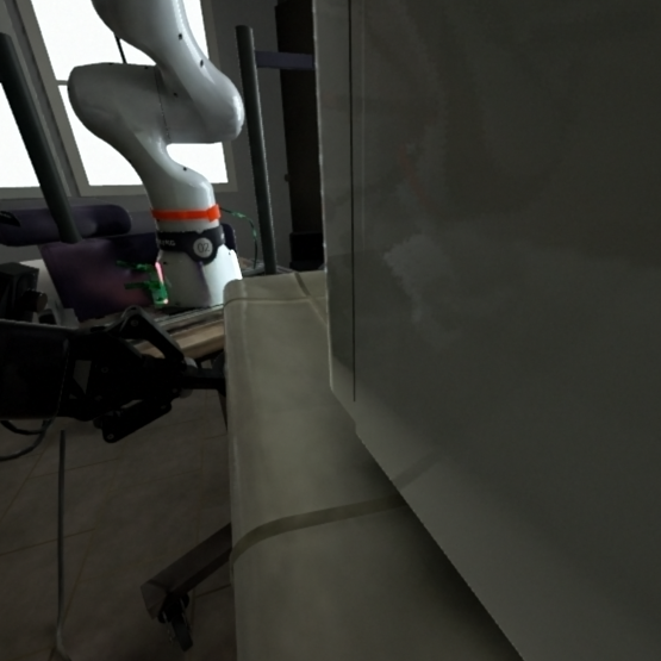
Q1. Measure how far the point at (170, 122) and the point at (149, 179) are from each other. In centimeters, please.
A1. approximately 10 cm

Q2. Measure how far the point at (438, 637) and the point at (155, 312) are from each other. In centimeters, please.
A2. approximately 74 cm

Q3. Measure how far the point at (404, 588) and the point at (211, 481) are from each other. In centimeters, please.
A3. approximately 135 cm

Q4. Give me the range from the camera to the point at (211, 481). In centimeters, please.
A4. approximately 124 cm

Q5. Which is further off, the point at (404, 588) or the point at (139, 379)?
A5. the point at (139, 379)

Q6. From the camera, how far is the point at (438, 637)? In centimeters, please.
A6. approximately 6 cm

Q7. Please tell me whether the point at (170, 122) or the point at (155, 312) is farther from the camera.
A7. the point at (155, 312)

